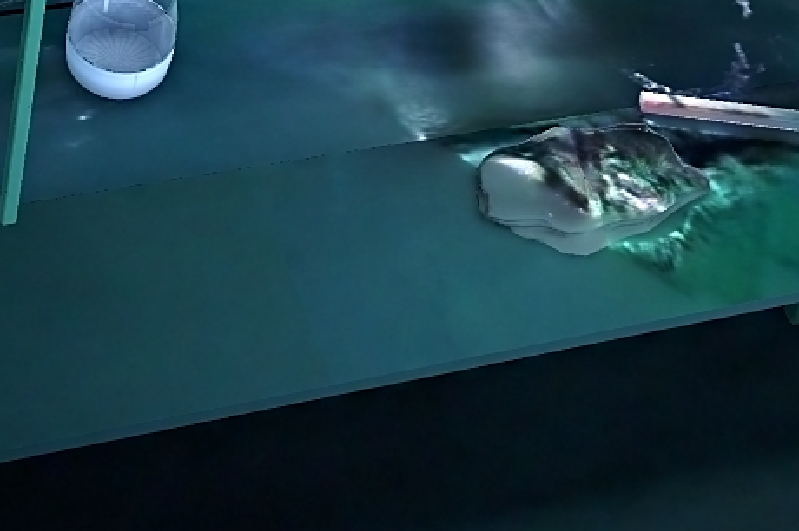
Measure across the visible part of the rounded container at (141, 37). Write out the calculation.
Real span ≈ 15.7 cm
Edge pixels: (69, 19), (175, 35)
Apparent span = √((175 - 69)² + (35 - 19)²) = 107 px
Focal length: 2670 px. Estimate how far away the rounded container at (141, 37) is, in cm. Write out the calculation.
Distance from the camera = focal length × real span / apparent span = 2670 × 15.7 / 107 = 391.8 cm
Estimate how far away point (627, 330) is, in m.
4.079
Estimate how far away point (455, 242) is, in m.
4.082
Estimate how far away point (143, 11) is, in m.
4.150
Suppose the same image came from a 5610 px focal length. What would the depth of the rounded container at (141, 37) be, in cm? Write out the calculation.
Distance from the camera = focal length × real span / apparent span = 5610 × 15.7 / 107 = 823.1 cm
